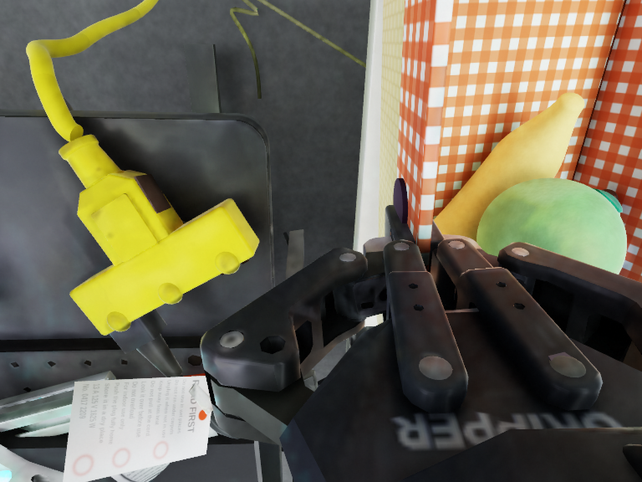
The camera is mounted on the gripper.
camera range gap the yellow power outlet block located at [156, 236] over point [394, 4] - 0.056 m
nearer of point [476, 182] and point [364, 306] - point [364, 306]
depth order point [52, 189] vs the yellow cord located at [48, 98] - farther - point [52, 189]
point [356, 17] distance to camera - 0.892 m
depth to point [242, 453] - 0.279 m
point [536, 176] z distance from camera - 0.203 m
